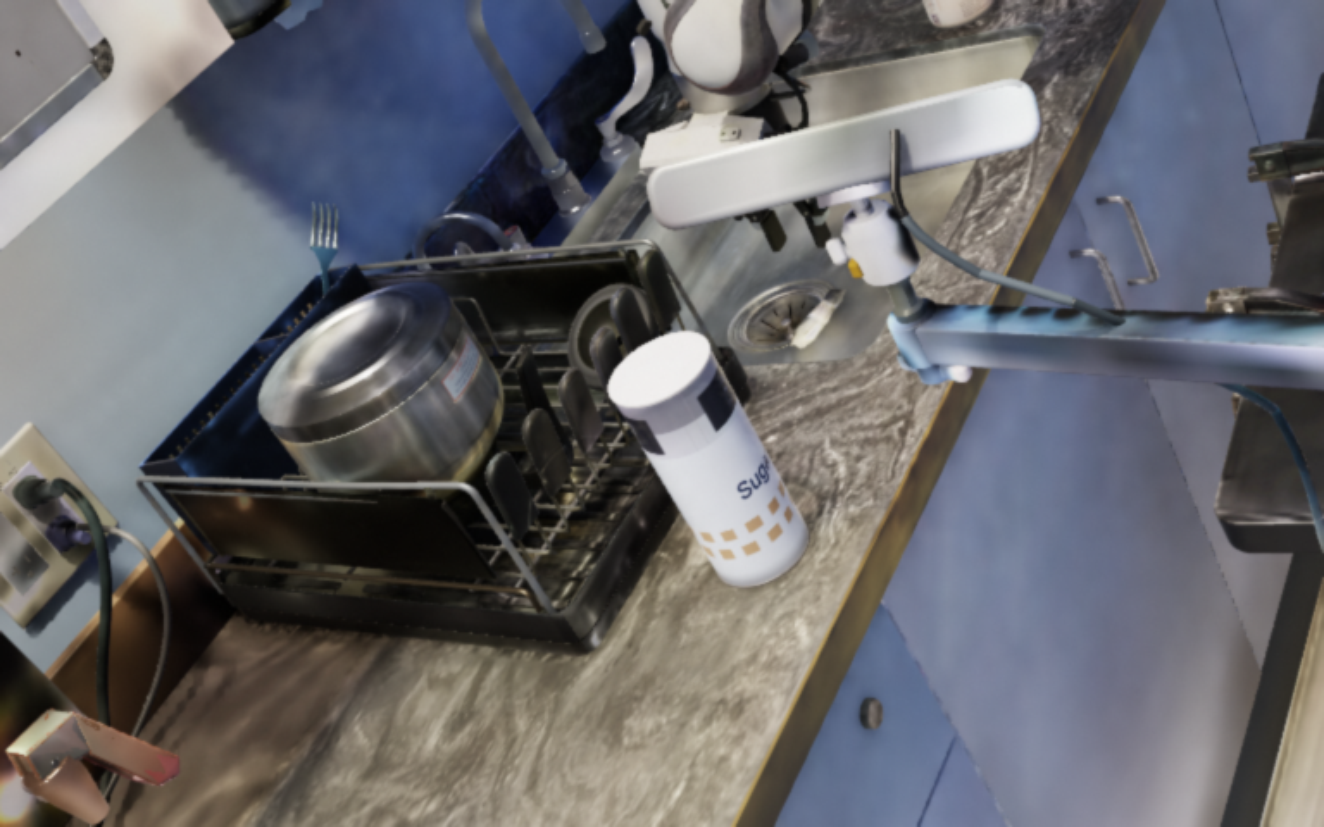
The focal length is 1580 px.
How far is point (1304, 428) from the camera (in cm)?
112.9
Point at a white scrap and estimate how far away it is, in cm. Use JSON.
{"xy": [819, 319], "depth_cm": 162.7}
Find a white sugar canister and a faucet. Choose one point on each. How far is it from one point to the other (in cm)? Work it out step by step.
White sugar canister: pixel (664, 385), depth ≈ 103.5 cm
Faucet: pixel (618, 162), depth ≈ 173.4 cm
Difference in the image plane ≈ 26.2 cm
Depth difference = 173.4 - 103.5 = 69.9 cm
Straight-line distance = sqrt(difference in the image plane^2 + depth difference^2) = sqrt(26.2^2 + 69.9^2) = 74.6 cm
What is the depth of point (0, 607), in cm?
124.3
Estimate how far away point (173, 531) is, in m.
1.33
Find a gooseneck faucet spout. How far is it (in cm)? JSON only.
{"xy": [476, 28], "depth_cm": 156.8}
